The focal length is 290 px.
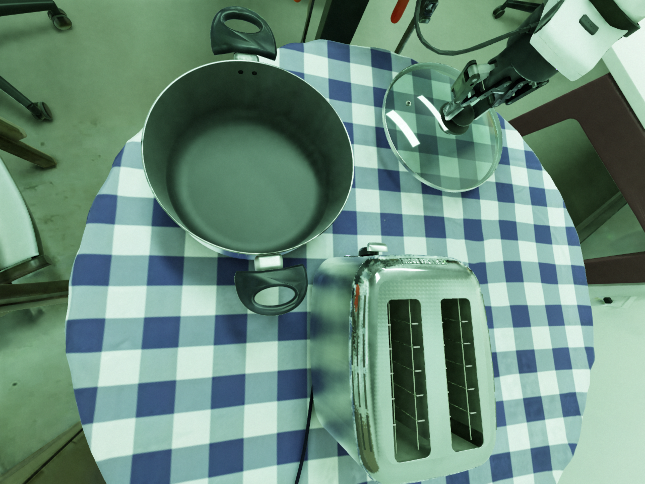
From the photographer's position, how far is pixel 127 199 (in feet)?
1.297

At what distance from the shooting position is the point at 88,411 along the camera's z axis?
345 millimetres

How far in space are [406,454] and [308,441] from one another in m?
0.182

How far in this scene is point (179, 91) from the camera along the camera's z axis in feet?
1.149

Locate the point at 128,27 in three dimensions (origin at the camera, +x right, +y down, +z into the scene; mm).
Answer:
(-784, -865, 1179)

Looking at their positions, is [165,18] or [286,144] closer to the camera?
[286,144]

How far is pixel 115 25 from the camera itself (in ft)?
3.823

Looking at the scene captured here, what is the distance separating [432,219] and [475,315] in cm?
26.2

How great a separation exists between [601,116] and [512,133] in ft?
1.703

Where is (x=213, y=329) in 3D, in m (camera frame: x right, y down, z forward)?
(-0.148, 0.120, 0.397)

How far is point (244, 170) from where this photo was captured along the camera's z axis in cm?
44.4

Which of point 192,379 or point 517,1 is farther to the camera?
point 517,1

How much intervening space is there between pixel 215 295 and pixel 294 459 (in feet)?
0.809

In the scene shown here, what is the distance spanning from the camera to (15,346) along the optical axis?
911mm

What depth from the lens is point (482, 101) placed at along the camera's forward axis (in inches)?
18.49

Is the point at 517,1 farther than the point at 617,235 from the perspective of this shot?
Yes

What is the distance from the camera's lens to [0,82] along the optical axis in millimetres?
917
